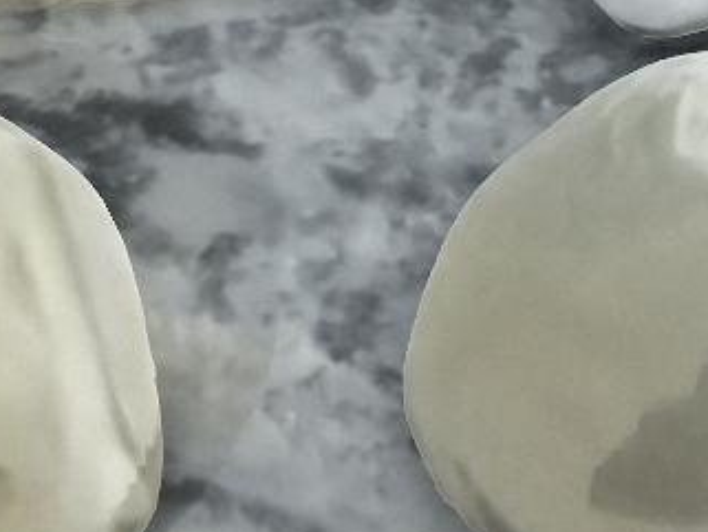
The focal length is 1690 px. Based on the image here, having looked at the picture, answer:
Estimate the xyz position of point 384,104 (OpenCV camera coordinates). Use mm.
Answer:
(9, -45, 476)

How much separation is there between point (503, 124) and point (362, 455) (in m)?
0.117

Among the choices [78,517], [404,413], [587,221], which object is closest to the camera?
[78,517]

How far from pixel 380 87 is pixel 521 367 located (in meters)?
0.134

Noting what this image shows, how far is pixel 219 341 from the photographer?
0.422 metres

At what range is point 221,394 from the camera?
412 mm

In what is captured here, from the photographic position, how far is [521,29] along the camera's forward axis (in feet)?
1.633

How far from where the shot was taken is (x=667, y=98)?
407 millimetres

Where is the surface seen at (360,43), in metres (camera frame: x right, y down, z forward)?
(0.002, -0.065, 0.491)

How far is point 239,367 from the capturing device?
0.417m

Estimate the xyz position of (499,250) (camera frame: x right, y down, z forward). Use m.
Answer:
(0.033, -0.004, 0.389)

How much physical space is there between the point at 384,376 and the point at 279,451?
0.112ft

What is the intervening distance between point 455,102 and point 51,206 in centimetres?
14.1

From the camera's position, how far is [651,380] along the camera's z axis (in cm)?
35.4

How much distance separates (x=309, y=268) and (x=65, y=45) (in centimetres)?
10.7

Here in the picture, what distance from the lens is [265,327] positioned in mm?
425

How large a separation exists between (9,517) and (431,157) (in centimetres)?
16.9

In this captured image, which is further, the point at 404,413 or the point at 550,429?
the point at 404,413

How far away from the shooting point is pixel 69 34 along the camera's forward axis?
0.488 m

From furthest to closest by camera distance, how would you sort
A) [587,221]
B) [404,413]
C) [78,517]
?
1. [404,413]
2. [587,221]
3. [78,517]

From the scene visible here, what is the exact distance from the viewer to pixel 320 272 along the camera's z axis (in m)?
0.437

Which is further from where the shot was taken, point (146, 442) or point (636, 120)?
point (636, 120)
